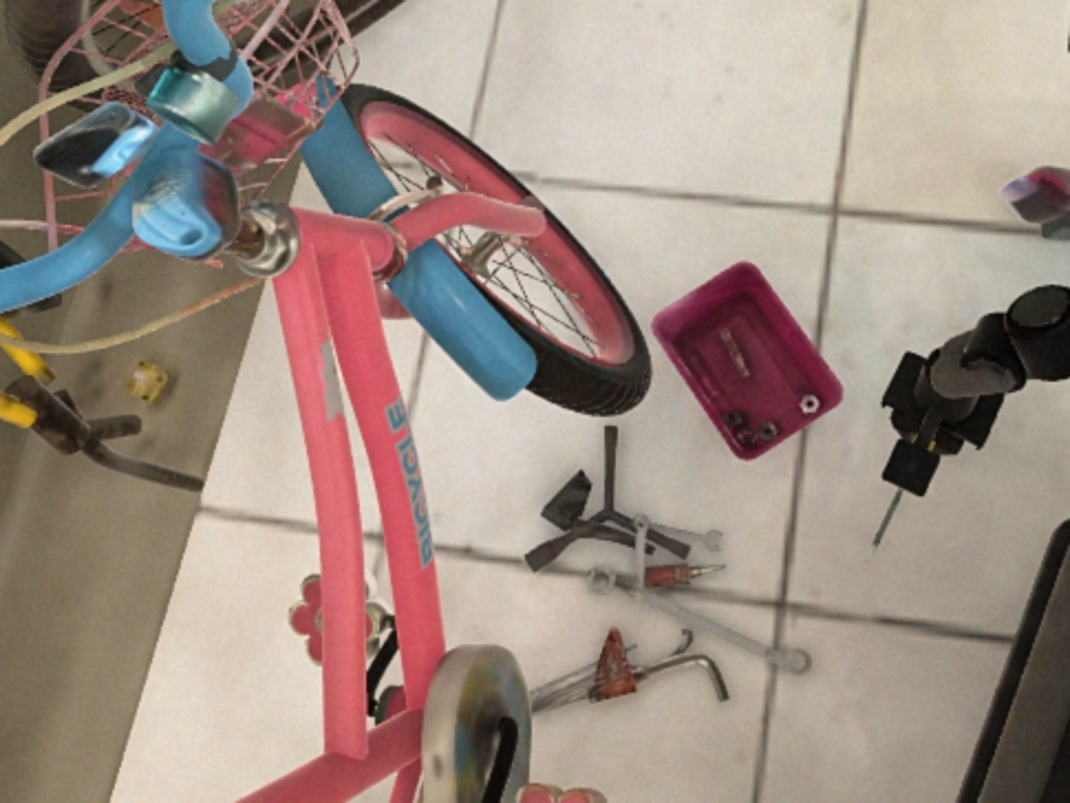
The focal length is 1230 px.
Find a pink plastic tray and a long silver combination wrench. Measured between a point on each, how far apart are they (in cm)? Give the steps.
Pink plastic tray: pixel (744, 347), depth ~ 136.8 cm
Long silver combination wrench: pixel (698, 621), depth ~ 128.4 cm
Gap across the image ~ 29.0 cm
Depth gap = 136.8 - 128.4 = 8.4 cm
Total distance = sqrt(gap across the image**2 + depth gap**2) = sqrt(29.0**2 + 8.4**2) = 30.2 cm
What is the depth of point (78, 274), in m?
0.760
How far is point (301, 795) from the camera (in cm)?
84.2
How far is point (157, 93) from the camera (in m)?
0.663
